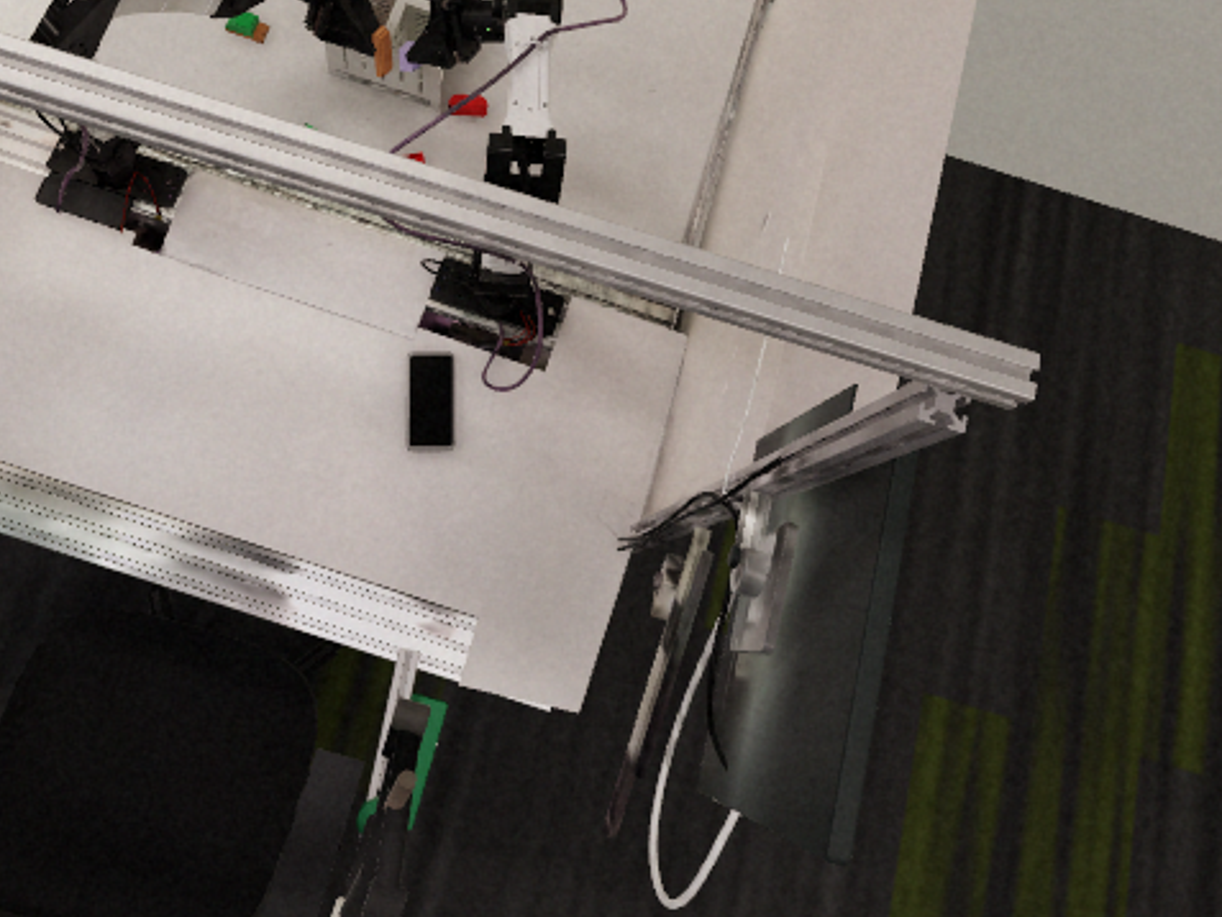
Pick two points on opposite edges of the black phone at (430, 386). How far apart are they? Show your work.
True size ≈ 15.1 cm
Edges: (430, 350), (430, 450)
Size in pixels = 450 - 350 = 100 px
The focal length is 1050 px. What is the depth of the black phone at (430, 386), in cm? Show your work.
Distance from the camera = focal length * true size / size in pixels = 1050 * 15.1 / 100 = 158.6 cm
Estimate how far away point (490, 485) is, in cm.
155.5
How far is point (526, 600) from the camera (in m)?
1.51
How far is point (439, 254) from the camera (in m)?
1.65
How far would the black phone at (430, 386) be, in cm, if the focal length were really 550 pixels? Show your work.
Distance from the camera = focal length * true size / size in pixels = 550 * 15.1 / 100 = 83.0 cm
